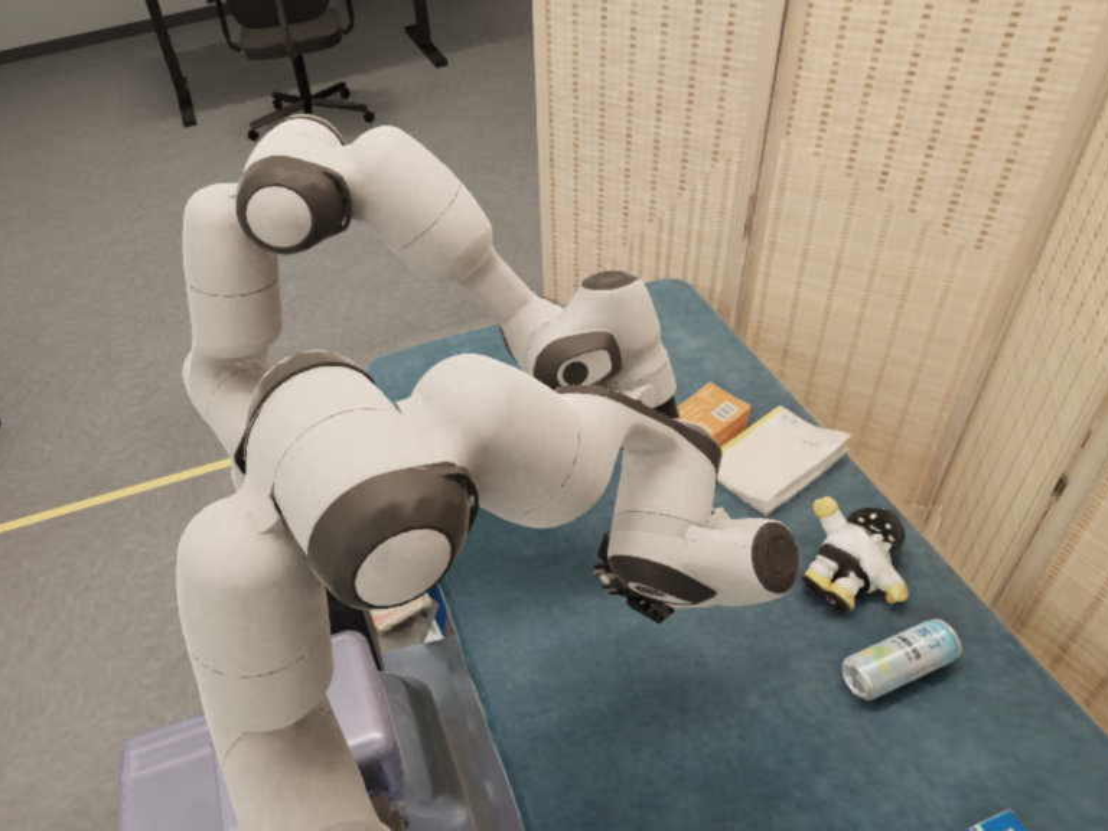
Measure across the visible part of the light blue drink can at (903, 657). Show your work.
True span ≈ 15.2 cm
Opposite edges: (847, 684), (954, 633)
Span in pixels = √((954 − 847)² + (684 − 633)²) = 119 px
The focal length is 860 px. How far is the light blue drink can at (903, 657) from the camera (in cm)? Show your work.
Depth = focal length × true span / span in pixels = 860 × 15.2 / 119 = 109.8 cm
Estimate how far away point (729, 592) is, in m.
0.851
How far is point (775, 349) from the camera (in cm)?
191.1
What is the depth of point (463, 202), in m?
0.959
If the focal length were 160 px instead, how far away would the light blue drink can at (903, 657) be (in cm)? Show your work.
Depth = focal length × true span / span in pixels = 160 × 15.2 / 119 = 20.4 cm
